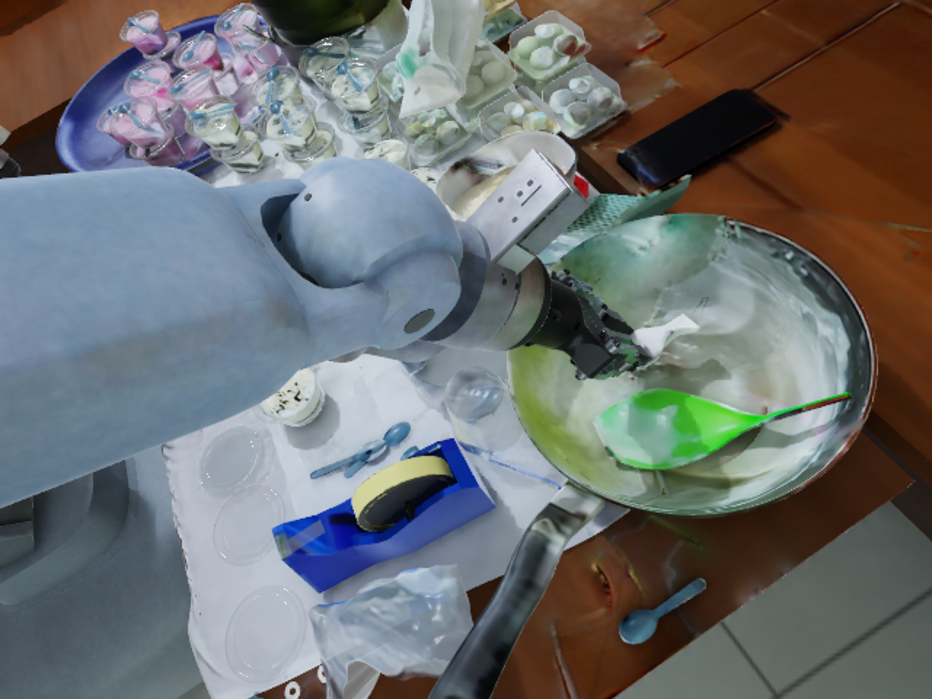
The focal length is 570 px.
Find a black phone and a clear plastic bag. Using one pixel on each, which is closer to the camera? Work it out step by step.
Black phone: pixel (696, 147), depth ≈ 66.7 cm
Clear plastic bag: pixel (425, 600), depth ≈ 45.5 cm
Comparison: 45.5 < 66.7
Closer to the camera: clear plastic bag
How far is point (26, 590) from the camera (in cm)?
78.1
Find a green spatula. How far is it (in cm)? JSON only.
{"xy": [705, 425], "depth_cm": 49.8}
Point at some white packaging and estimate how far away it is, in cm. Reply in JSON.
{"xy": [440, 41], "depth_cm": 66.9}
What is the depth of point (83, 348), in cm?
17.7
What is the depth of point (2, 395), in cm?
16.2
